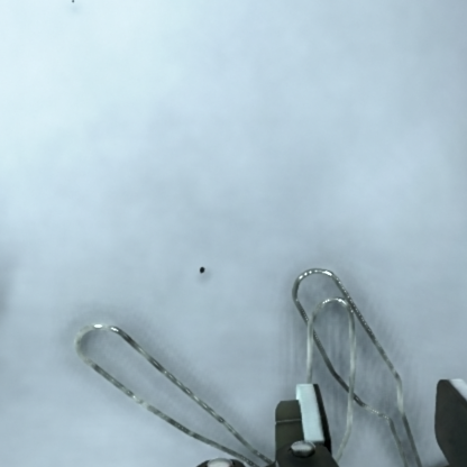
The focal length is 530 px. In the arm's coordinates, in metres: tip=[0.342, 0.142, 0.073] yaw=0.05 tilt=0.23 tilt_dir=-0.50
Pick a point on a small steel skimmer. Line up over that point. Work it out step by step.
Small steel skimmer: pixel (347, 305)
Where the gripper would land: (338, 359)
Gap right in the image ~ -0.001 m
Gap up in the image ~ 0.025 m
Image right, in the arm's axes = (cos(yaw), sin(yaw)) = (cos(0.05), sin(0.05)) = (0.999, 0.050)
Image up, in the arm's axes = (-sin(yaw), cos(yaw)) = (-0.050, 0.999)
Move = gap right * image right + gap up * image up = -0.001 * (0.999, 0.050) + 0.025 * (-0.050, 0.999) = (-0.002, 0.025) m
Goal = tip + move = (0.342, 0.142) + (-0.002, 0.025) = (0.340, 0.167) m
Length of the move = sqrt((-0.002)**2 + 0.025**2) = 0.025 m
Lined up before the move (within 0.02 m)? 0.025 >= 0.02, so no
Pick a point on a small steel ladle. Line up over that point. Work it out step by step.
Small steel ladle: pixel (162, 414)
Where the gripper would land: (338, 359)
Gap right in the image ~ -0.066 m
Gap up in the image ~ -0.011 m
Image right, in the arm's axes = (cos(yaw), sin(yaw)) = (cos(0.05), sin(0.05)) = (0.999, 0.050)
Image up, in the arm's axes = (-sin(yaw), cos(yaw)) = (-0.050, 0.999)
Move = gap right * image right + gap up * image up = -0.066 * (0.999, 0.050) + (-0.011) * (-0.050, 0.999) = (-0.065, -0.014) m
Goal = tip + move = (0.342, 0.142) + (-0.065, -0.014) = (0.277, 0.128) m
Length of the move = sqrt((-0.065)**2 + (-0.014)**2) = 0.066 m
Lined up before the move (within 0.02 m)? 0.066 >= 0.02, so no
